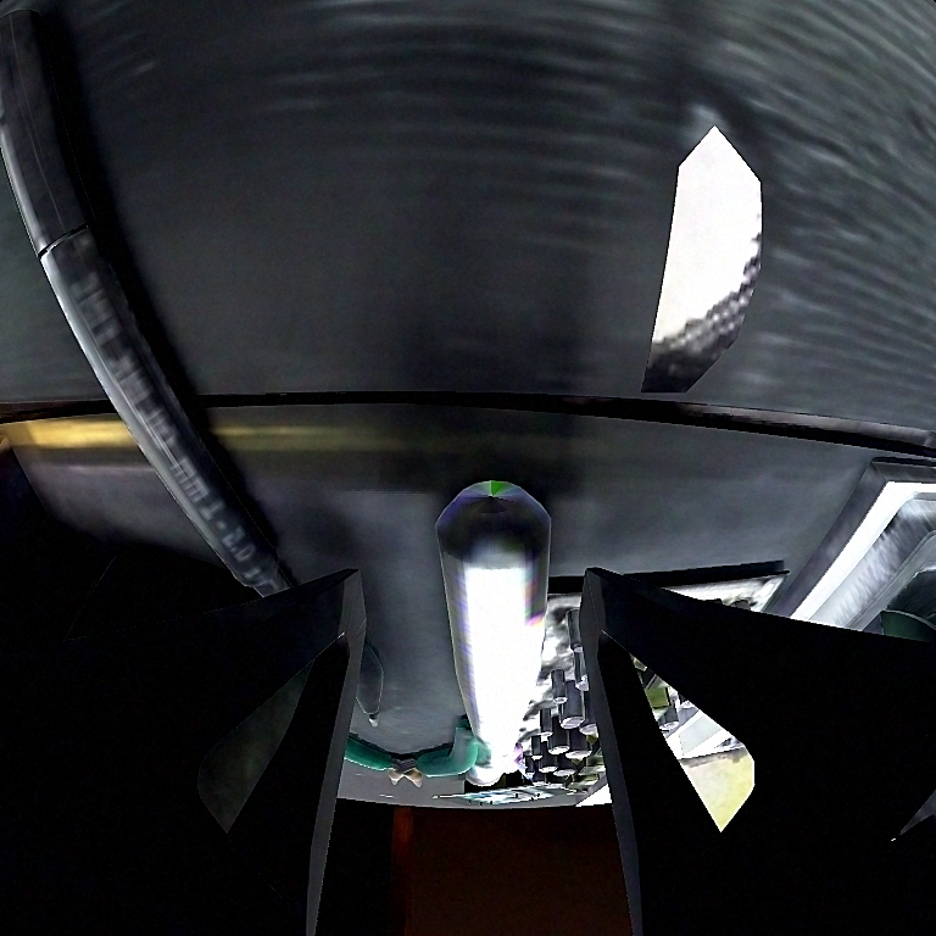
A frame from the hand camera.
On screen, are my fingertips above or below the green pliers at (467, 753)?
above
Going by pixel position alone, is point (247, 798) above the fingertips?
no
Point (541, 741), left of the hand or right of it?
right
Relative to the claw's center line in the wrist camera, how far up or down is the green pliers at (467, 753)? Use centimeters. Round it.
down: 11 cm
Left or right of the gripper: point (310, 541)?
left
